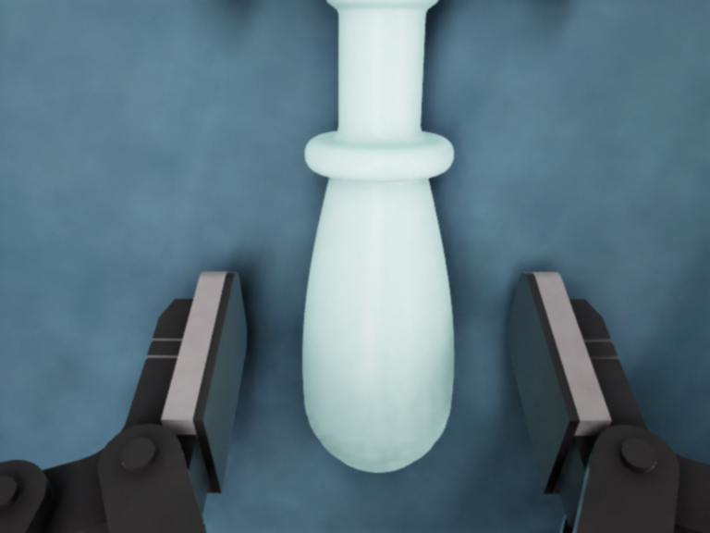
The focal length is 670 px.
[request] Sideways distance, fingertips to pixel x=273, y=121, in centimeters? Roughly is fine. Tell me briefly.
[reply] Best guess: 2 cm left.
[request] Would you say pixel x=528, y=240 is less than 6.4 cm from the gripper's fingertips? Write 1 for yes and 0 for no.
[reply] 1
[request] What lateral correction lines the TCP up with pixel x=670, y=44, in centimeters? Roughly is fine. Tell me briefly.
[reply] That's 6 cm right.
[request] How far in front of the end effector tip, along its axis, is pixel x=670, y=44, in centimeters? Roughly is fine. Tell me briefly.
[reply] 3 cm ahead.
